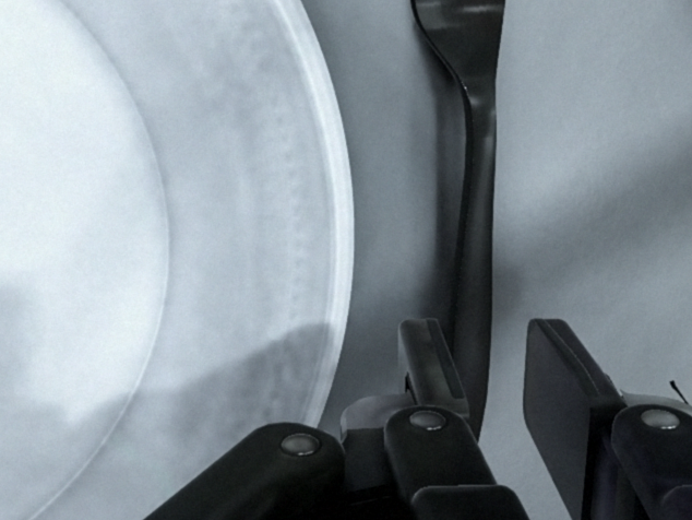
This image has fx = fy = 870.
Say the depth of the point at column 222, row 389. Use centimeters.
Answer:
Somewhere near 19.9 centimeters.
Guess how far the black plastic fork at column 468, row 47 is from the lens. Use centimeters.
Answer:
Depth: 21.5 centimeters.
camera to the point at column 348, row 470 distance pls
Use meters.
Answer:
Depth: 0.123 meters.
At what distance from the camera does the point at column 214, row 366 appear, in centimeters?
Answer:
Its depth is about 19.9 centimeters.
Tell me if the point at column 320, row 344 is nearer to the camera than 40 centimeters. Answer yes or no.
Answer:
Yes
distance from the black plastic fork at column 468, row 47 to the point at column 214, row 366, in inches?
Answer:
Looks like 3.9 inches.
